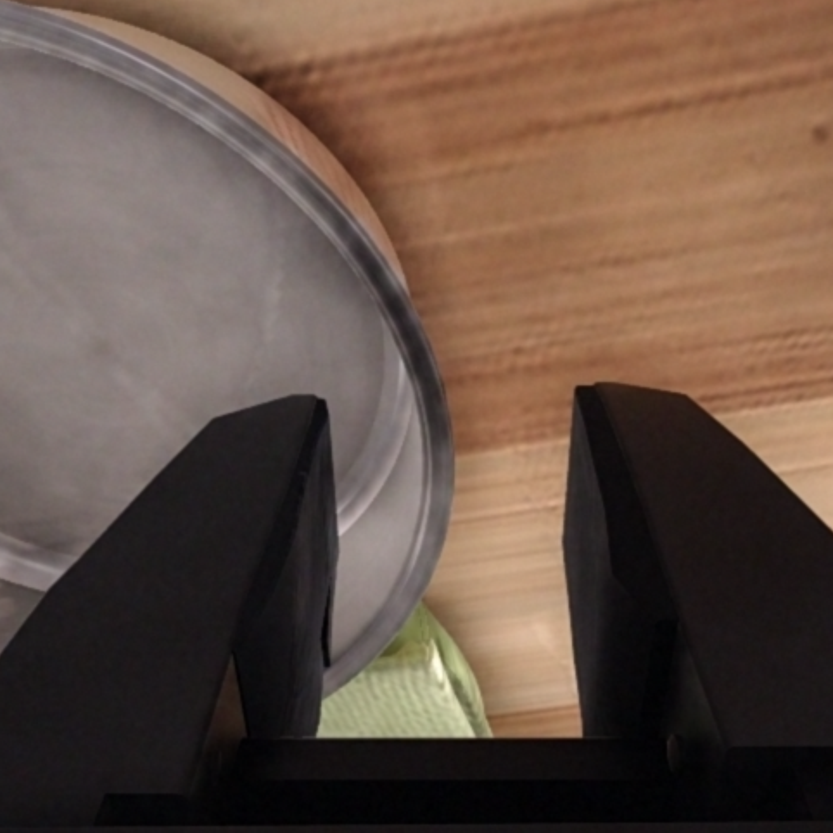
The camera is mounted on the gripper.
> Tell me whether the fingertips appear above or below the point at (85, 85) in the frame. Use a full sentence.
The fingertips appear below the point at (85, 85) in the frame.
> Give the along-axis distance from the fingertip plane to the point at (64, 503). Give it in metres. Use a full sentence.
The along-axis distance from the fingertips to the point at (64, 503) works out to 0.025 metres.
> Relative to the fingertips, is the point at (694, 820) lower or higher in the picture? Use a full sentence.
In the picture, the point at (694, 820) appears lower than the fingertips.
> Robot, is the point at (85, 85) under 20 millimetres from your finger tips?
no
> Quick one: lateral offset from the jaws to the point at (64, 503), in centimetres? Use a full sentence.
With respect to the gripper tips, the lateral displacement of the point at (64, 503) is 6.0 centimetres left.
